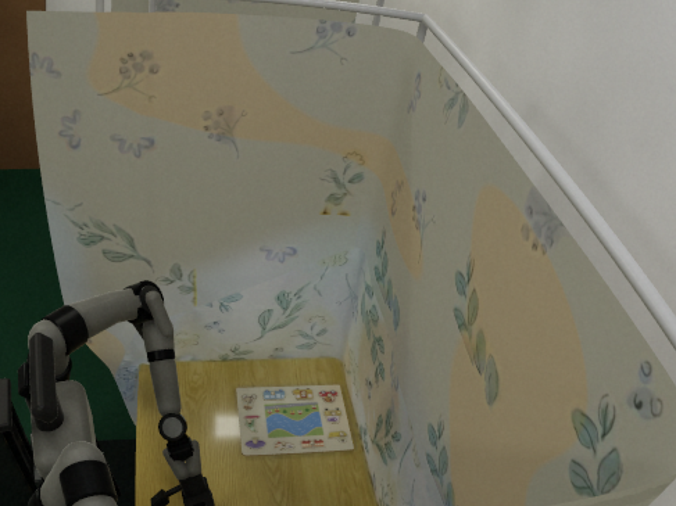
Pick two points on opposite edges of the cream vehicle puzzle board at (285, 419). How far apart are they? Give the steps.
Physical size ≈ 29.6 cm
Endpoints: (238, 422), (346, 417)
Size in pixels = √((346 - 238)² + (422 - 417)²) = 108 px
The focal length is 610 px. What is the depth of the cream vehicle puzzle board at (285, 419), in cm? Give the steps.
Distance from the camera = focal length × physical size / size in pixels = 610 × 29.6 / 108 = 167.2 cm
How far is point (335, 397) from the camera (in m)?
1.676
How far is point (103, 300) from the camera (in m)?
1.133
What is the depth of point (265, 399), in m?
1.615
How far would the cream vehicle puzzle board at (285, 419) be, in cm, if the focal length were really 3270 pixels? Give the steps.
Distance from the camera = focal length × physical size / size in pixels = 3270 × 29.6 / 108 = 896.2 cm
